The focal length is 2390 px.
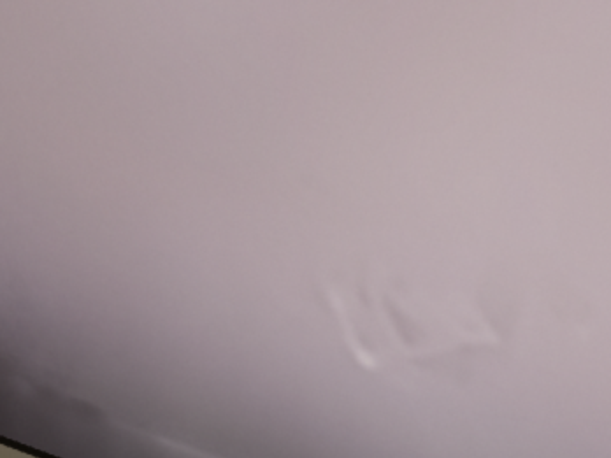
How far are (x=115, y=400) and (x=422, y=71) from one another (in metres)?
0.212

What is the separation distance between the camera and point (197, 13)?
79.1 cm

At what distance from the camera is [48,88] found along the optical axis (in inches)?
32.91

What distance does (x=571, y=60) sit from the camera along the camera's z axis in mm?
739

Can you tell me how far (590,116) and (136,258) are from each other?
19.4cm

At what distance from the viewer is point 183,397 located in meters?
0.889

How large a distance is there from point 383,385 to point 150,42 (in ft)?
0.484

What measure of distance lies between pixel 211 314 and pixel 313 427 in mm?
56

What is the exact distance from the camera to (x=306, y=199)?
2.669 ft

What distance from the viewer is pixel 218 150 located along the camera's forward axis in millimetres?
818

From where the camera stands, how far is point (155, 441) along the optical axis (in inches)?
35.73

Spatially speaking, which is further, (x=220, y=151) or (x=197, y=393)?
(x=197, y=393)

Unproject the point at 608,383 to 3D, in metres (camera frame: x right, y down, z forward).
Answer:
(0.102, 0.052, 0.801)

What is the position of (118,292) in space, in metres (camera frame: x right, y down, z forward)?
(-0.068, 0.023, 0.874)

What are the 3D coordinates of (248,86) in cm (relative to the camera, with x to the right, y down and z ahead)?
(-1.9, -4.8, 79.8)

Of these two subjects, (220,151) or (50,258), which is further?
(50,258)

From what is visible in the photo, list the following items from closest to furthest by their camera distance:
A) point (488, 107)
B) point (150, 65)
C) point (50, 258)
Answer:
1. point (488, 107)
2. point (150, 65)
3. point (50, 258)

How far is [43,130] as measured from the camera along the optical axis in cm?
84.8

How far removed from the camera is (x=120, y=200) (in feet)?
2.788

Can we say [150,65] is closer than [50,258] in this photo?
Yes

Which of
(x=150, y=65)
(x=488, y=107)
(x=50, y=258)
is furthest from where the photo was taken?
(x=50, y=258)

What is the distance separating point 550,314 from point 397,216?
6.1 cm

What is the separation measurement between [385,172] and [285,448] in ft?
0.448
